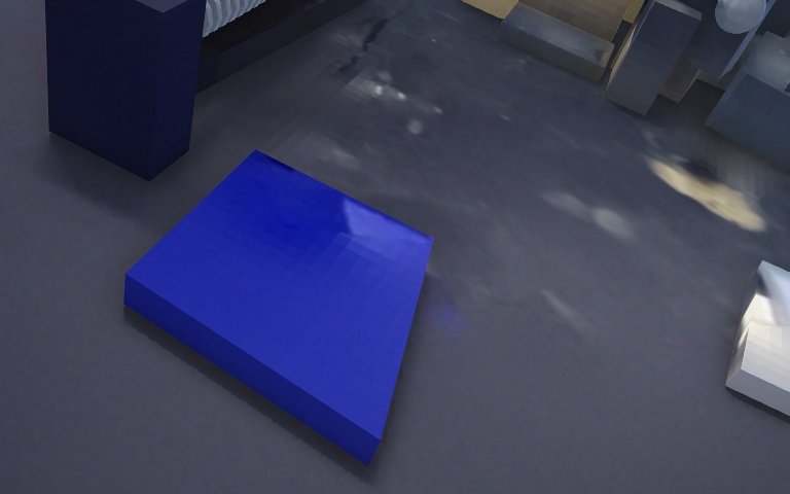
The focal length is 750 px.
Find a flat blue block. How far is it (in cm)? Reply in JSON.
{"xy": [287, 243], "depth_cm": 15.0}
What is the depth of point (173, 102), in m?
0.157
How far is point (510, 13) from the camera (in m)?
0.272
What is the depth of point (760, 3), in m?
0.208
